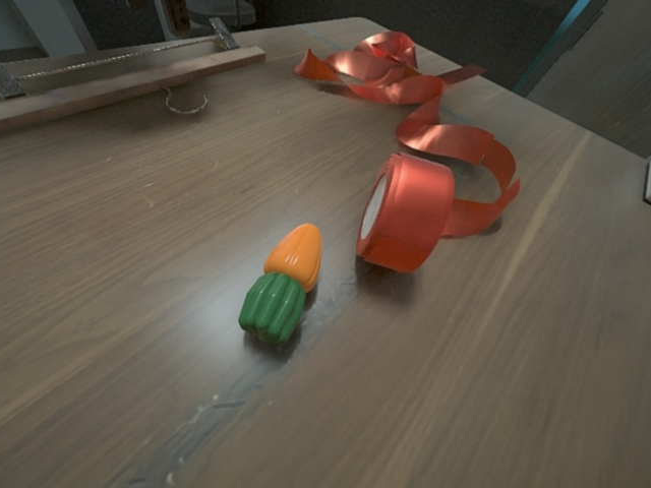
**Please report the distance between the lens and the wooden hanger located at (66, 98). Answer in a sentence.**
The depth of the wooden hanger located at (66, 98) is 23 cm.

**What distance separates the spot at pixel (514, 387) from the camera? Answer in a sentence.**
The spot at pixel (514, 387) has a depth from the camera of 18 cm.

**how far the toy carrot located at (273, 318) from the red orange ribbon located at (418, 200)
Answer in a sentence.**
The distance separating the toy carrot located at (273, 318) and the red orange ribbon located at (418, 200) is roughly 11 cm.

